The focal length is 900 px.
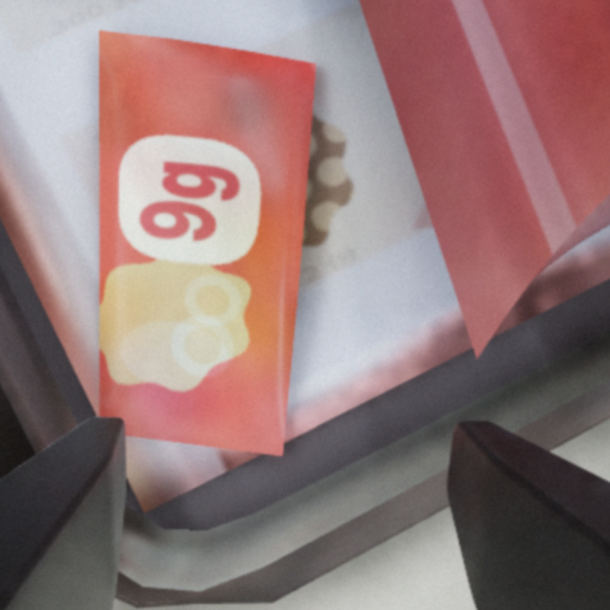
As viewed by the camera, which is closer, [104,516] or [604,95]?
[104,516]

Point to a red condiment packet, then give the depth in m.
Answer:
(221, 116), 0.181 m

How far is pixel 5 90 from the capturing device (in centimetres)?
18.6

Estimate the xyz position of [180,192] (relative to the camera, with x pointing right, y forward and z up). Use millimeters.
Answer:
(-25, 177, 22)

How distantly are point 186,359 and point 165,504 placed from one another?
0.029 metres

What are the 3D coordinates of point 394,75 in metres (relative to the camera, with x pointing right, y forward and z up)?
(0.017, 0.172, 0.044)

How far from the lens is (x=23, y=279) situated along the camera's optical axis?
0.181 meters

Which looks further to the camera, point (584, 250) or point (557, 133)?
point (584, 250)

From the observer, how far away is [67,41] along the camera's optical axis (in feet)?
0.621

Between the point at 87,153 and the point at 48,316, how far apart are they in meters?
0.035

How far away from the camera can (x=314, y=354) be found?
7.22 inches

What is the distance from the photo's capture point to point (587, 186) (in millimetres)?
146

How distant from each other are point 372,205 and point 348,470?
5.5 centimetres

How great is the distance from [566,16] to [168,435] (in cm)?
10.5

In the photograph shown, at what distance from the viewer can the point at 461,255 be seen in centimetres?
16.0

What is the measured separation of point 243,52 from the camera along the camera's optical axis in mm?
188

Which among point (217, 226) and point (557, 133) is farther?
point (217, 226)

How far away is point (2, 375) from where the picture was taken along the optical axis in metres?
0.161
